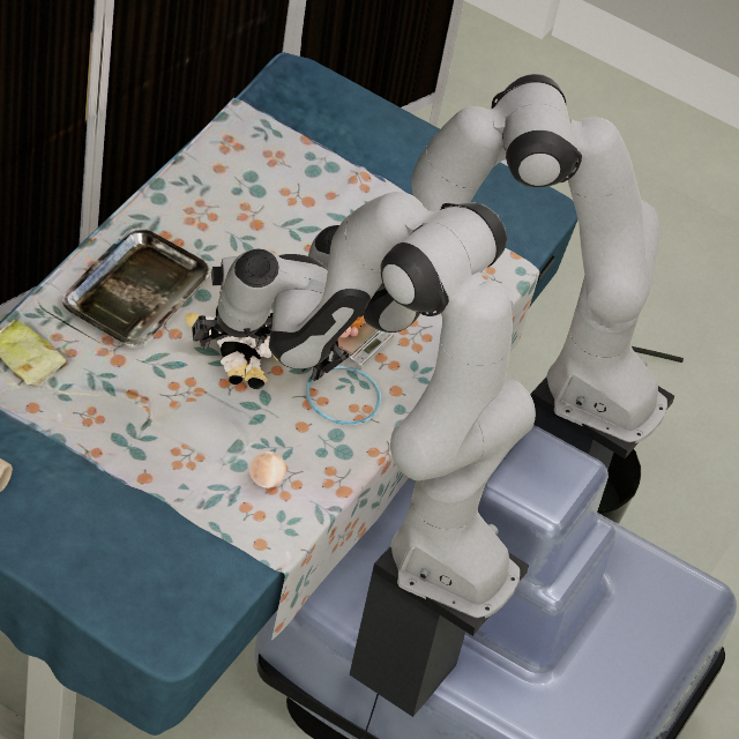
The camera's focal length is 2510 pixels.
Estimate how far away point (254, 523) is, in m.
4.274
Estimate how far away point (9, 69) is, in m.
4.750
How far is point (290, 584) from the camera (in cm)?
426.7
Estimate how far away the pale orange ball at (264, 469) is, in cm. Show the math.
True span ≈ 6.3 cm
Edge pixels: (249, 469), (286, 469)
Span in pixels = 286 − 249 = 37 px
Depth = focal length × true span / span in pixels = 2510 × 6.3 / 37 = 427.4 cm
